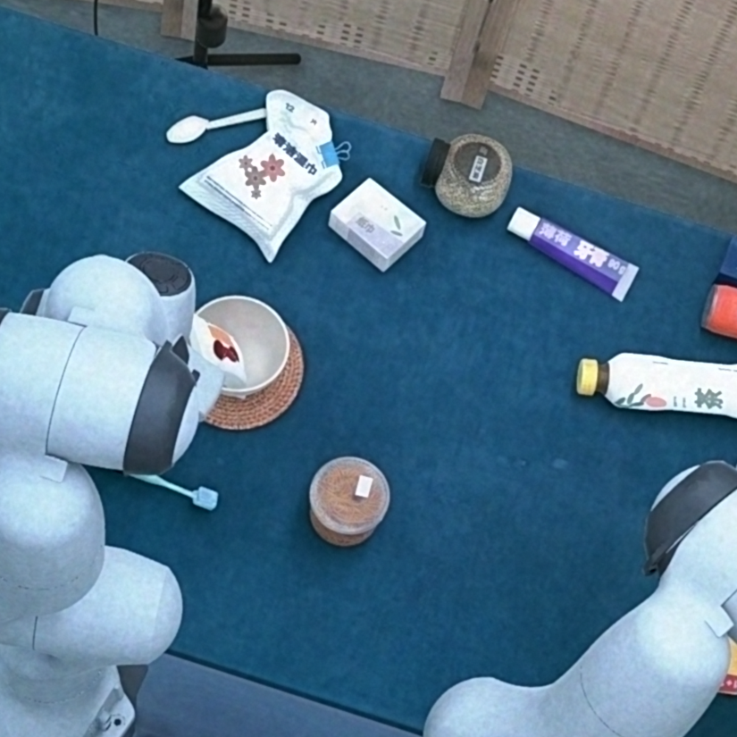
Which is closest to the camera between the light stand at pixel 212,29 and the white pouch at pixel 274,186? white pouch
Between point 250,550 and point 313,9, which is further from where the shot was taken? point 313,9
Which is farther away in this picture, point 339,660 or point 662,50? point 662,50
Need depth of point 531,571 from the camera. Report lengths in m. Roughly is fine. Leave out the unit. 2.5
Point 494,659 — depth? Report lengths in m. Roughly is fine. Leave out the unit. 2.4
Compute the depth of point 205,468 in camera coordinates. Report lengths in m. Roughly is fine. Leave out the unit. 2.5
